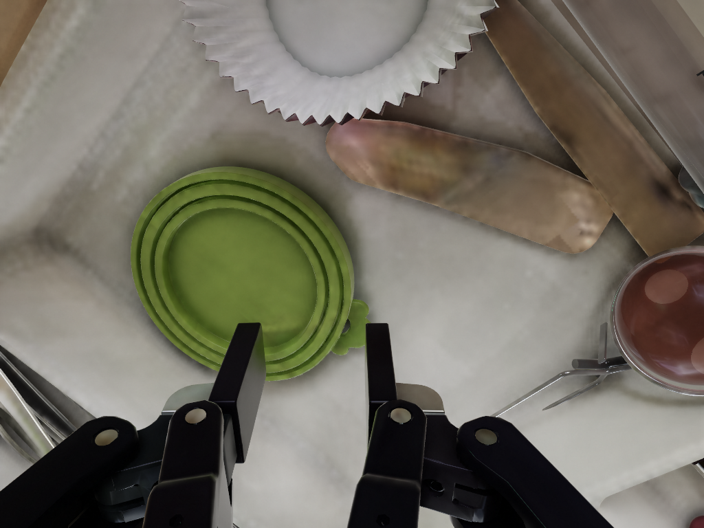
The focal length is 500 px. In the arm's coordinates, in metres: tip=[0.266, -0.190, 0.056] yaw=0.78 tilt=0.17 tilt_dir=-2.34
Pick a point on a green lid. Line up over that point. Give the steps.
Green lid: pixel (233, 234)
Going straight down, the gripper lands at: (336, 290)
Gap right in the image ≈ -0.043 m
Gap up in the image ≈ 0.018 m
Image right, in the arm's axes = (cos(yaw), sin(yaw)) = (cos(0.78), sin(0.78)) = (0.711, 0.703)
Image up, in the arm's axes = (-sin(yaw), cos(yaw)) = (-0.703, 0.711)
Move = gap right · image right + gap up · image up = -0.043 · (0.711, 0.703) + 0.018 · (-0.703, 0.711) = (-0.043, -0.017) m
Target = tip + move = (0.266, -0.190) + (-0.043, -0.017) = (0.223, -0.207) m
Length of the move = √((-0.043)² + (-0.017)²) = 0.046 m
Lined up before the move (within 0.02 m)? 0.046 ≥ 0.02, so no
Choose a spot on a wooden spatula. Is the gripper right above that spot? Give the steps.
Wooden spatula: pixel (515, 39)
Going straight down, the gripper lands at: (336, 290)
Gap right in the image ≈ 0.055 m
Gap up in the image ≈ 0.090 m
Image right, in the arm's axes = (cos(yaw), sin(yaw)) = (cos(0.78), sin(0.78)) = (0.711, 0.703)
Image up, in the arm's axes = (-sin(yaw), cos(yaw)) = (-0.703, 0.711)
Move = gap right · image right + gap up · image up = 0.055 · (0.711, 0.703) + 0.090 · (-0.703, 0.711) = (-0.024, 0.103) m
Target = tip + move = (0.266, -0.190) + (-0.024, 0.103) = (0.242, -0.087) m
Length of the move = √((-0.024)² + 0.103²) = 0.106 m
Lined up (within 0.02 m)? 0.106 ≥ 0.02, so no
